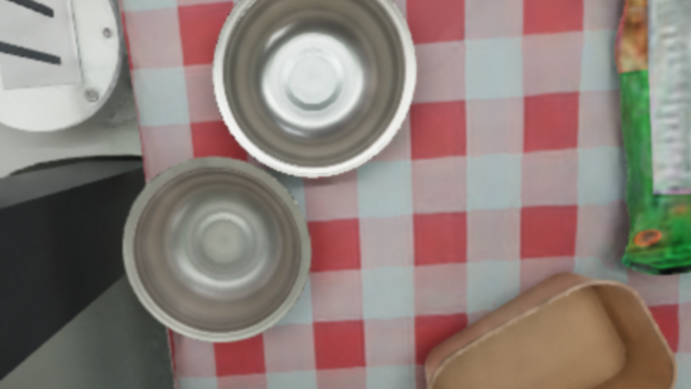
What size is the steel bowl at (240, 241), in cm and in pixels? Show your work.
Real size ≈ 13.3 cm
Edge pixels: (122, 249), (310, 249)
Size in the image = 310 − 122 = 188 px
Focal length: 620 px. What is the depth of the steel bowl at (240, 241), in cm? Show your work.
Depth = focal length × real size ÷ size in the image = 620 × 13.3 ÷ 188 = 43.9 cm
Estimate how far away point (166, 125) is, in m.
0.464
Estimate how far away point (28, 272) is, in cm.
57.2
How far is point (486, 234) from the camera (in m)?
0.473
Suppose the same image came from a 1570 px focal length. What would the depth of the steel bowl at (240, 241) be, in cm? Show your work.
Depth = focal length × real size ÷ size in the image = 1570 × 13.3 ÷ 188 = 111.1 cm
